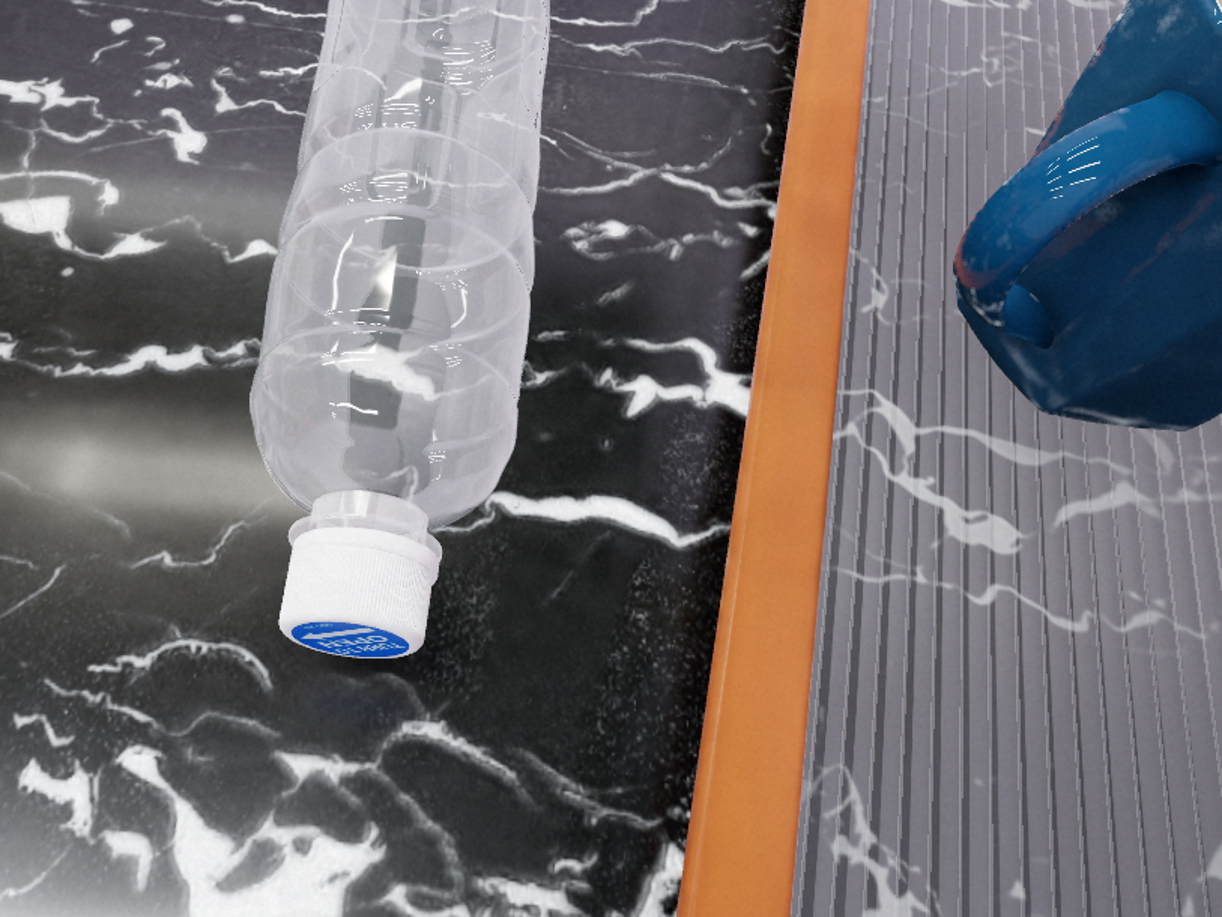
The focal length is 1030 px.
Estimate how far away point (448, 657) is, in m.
0.240
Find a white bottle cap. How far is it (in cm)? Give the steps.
Location: (331, 582)
Edges: (284, 591), (428, 612)
Size in pixels = √((428 − 284)² + (612 − 591)²) = 146 px
Actual size ≈ 3.0 cm
Distance = focal length × actual size / size in pixels = 1030 × 3.0 / 146 = 21.2 cm
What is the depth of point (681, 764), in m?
0.232
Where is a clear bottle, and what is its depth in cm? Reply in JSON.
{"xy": [427, 366], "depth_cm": 21.4}
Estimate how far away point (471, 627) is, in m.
0.244
